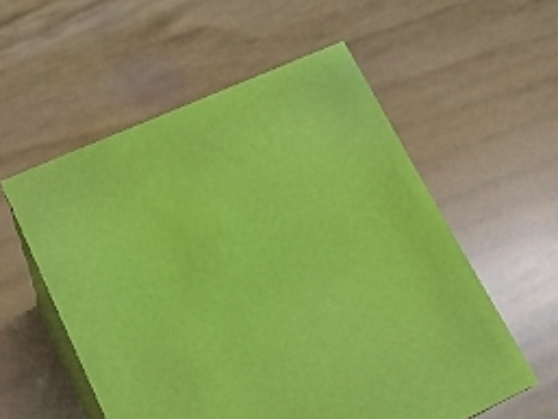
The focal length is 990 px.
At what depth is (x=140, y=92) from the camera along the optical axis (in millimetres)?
197

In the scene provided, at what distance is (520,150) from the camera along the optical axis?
0.204 metres

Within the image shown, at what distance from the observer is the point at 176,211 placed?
0.428ft

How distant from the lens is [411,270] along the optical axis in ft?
0.435

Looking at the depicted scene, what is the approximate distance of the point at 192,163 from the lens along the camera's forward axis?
13.3 cm

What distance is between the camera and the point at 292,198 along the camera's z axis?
0.134 metres

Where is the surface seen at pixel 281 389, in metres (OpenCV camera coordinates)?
(0.000, 0.023, 0.124)

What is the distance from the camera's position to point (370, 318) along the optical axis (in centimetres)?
12.9

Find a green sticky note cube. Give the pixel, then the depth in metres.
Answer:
[335, 337], 0.127 metres

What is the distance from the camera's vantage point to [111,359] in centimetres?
12.2
